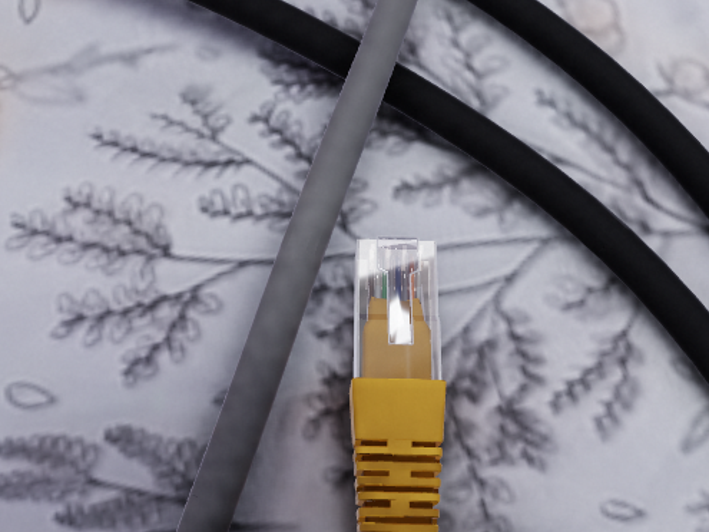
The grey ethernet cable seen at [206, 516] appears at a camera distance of 9.5 cm.
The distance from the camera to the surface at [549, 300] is 12.4 cm.
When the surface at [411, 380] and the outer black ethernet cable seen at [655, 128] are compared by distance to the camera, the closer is the surface at [411, 380].
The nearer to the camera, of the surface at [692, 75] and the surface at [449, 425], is the surface at [449, 425].
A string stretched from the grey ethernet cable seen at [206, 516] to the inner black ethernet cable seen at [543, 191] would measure 6.9 cm.
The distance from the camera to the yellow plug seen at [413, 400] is 10.7 cm.
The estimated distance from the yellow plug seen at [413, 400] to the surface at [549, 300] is 3.1 cm.
